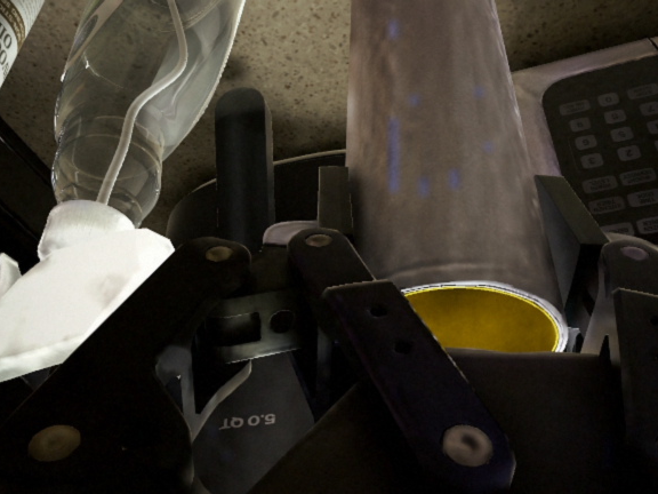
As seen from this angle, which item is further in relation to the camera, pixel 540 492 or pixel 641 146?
pixel 641 146

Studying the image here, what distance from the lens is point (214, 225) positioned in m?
0.492

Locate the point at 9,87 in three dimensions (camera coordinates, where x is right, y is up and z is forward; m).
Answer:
(-0.234, 0.117, 0.475)

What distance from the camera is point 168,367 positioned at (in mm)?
97

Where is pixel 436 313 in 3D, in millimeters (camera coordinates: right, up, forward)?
(28, -18, 171)

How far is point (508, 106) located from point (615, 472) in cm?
10.7

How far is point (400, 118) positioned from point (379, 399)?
0.298 ft

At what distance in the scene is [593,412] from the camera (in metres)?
0.089

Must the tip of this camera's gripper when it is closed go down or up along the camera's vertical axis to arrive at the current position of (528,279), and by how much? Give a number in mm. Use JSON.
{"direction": "down", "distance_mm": 18}

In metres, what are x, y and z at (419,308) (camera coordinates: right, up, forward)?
(0.024, -0.016, 0.172)

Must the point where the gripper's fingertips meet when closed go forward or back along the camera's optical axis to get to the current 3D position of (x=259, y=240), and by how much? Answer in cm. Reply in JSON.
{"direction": "forward", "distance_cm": 23.1}

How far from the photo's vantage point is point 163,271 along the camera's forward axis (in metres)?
0.111

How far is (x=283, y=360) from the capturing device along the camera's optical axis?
1.330ft

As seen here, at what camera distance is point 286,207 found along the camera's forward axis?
18.83 inches

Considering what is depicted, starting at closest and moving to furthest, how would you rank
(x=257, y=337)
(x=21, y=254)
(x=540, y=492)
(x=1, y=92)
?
(x=540, y=492)
(x=257, y=337)
(x=1, y=92)
(x=21, y=254)

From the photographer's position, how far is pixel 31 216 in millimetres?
508

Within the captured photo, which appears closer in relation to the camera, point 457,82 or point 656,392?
point 656,392

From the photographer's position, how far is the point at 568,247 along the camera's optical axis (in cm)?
13.8

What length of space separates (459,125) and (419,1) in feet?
0.183

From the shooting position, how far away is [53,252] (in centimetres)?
23.2

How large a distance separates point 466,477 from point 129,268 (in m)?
0.168

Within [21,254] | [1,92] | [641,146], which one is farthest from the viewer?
[21,254]

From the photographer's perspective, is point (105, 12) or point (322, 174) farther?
point (105, 12)

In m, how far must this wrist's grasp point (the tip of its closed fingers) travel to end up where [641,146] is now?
0.232

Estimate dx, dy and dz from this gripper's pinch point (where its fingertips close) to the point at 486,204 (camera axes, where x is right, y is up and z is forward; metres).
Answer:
(0.005, -0.003, -0.035)

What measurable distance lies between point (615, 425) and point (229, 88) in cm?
42.7

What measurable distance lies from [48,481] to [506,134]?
0.123 meters
